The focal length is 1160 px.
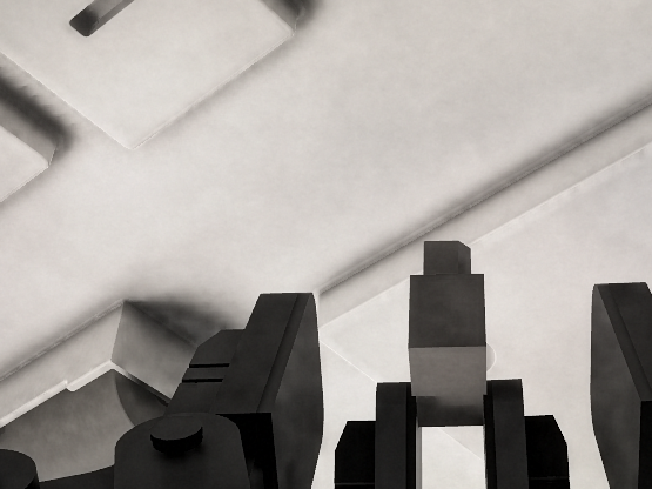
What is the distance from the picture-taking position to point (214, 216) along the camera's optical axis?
0.28 meters

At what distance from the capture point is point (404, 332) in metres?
0.29

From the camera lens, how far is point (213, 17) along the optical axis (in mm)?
234

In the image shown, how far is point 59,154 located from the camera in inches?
10.75

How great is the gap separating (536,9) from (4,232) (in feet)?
0.46

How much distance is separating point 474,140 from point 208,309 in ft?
0.29

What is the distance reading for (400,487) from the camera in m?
0.18

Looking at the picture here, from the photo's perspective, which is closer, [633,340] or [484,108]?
[633,340]

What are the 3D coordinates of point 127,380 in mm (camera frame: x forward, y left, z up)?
(298, 49, -34)

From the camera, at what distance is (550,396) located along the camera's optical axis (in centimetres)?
30.4

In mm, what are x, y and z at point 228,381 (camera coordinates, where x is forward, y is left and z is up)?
(130, 11, -15)

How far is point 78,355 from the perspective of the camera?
307mm

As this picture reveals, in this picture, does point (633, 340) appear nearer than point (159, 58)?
Yes

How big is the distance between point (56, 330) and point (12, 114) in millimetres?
75

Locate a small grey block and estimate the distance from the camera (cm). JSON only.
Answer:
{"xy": [432, 294], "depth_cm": 18.9}

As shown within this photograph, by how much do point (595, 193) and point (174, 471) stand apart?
163mm

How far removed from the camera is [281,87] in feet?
0.84
